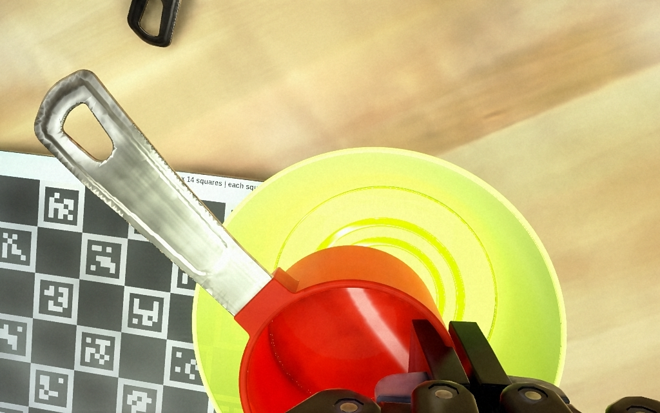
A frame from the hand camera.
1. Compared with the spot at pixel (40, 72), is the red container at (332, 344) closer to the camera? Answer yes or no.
Yes.
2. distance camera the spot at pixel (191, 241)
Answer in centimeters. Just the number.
14.5
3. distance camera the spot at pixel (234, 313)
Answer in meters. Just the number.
0.148
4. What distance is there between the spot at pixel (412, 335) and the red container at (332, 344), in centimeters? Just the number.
3.0
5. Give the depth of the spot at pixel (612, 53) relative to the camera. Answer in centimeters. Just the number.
23.3
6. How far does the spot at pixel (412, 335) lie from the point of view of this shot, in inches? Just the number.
6.4
